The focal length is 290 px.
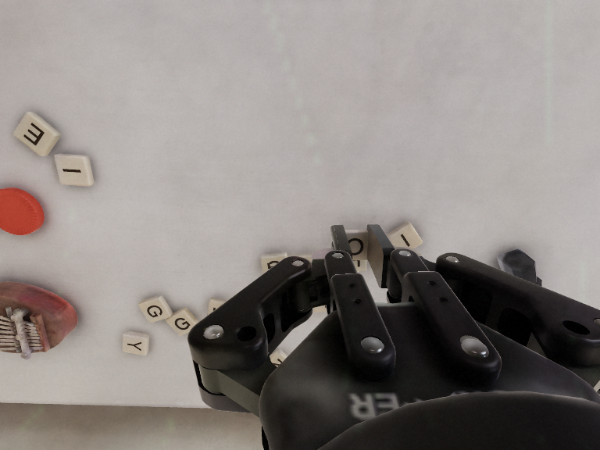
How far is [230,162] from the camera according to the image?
18.4 centimetres

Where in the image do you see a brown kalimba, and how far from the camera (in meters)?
(54, 320), 0.206 meters

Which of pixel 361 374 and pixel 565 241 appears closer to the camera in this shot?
pixel 361 374

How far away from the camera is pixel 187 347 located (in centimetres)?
23.9

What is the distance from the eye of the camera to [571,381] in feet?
0.228

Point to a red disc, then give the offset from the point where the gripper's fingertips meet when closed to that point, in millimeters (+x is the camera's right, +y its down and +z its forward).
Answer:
[12, 212], offset (-222, -18, 16)

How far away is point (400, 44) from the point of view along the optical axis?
6.33 inches

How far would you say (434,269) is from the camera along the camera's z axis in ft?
0.408

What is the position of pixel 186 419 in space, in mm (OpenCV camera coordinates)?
(-123, 210, 310)

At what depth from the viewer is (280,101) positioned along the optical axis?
0.171 meters

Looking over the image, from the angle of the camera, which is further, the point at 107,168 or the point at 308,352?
the point at 107,168

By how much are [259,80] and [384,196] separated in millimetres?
107

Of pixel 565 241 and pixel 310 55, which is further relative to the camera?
pixel 565 241

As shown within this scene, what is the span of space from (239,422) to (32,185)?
0.293 meters

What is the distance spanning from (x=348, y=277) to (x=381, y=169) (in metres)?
0.106

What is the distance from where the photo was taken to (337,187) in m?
0.191

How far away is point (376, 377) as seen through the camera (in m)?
0.070

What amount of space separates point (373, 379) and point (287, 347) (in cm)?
18.4

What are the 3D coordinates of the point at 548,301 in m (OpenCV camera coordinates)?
(0.081, 0.025, 0.093)
